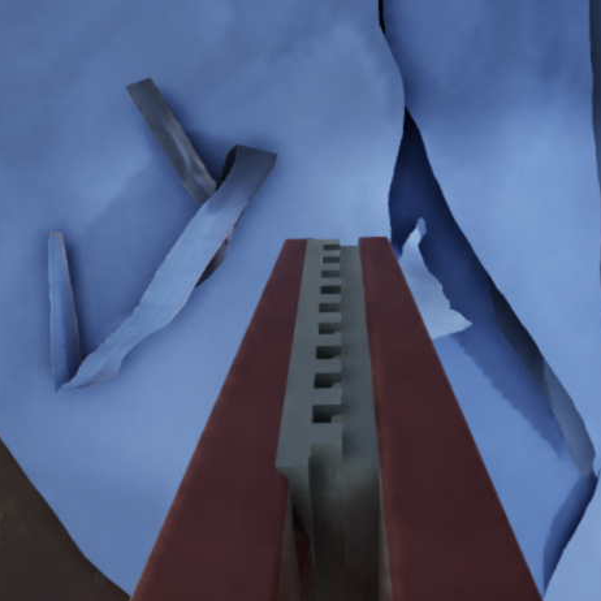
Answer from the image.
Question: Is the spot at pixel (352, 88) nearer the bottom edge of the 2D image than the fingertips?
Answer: no

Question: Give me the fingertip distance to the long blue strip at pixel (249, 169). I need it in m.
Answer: 0.14

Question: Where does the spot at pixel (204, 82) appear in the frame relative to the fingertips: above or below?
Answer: above

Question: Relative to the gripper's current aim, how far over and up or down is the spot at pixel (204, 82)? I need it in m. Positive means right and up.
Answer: (-0.05, 0.02)

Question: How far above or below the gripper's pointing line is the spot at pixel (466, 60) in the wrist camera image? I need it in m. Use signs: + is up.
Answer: 0.02

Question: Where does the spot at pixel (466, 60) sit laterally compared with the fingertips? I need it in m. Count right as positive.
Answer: 0.05

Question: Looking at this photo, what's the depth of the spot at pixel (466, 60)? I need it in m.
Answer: 0.19

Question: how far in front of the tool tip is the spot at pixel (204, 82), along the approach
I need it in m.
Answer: 0.15

